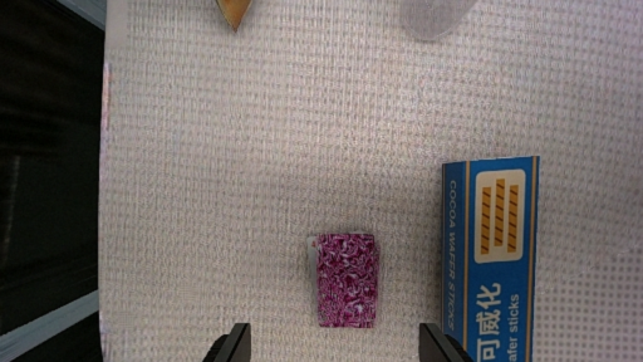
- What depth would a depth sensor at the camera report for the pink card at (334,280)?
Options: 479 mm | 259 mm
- 259 mm
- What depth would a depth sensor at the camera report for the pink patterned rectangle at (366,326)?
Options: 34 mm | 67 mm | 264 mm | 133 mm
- 264 mm
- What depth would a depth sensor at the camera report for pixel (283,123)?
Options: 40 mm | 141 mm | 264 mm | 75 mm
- 264 mm
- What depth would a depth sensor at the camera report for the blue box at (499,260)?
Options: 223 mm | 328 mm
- 223 mm
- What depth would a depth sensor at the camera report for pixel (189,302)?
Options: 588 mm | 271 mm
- 271 mm
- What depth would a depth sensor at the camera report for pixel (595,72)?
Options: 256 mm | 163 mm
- 256 mm
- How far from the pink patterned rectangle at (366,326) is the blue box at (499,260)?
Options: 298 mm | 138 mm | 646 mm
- 138 mm
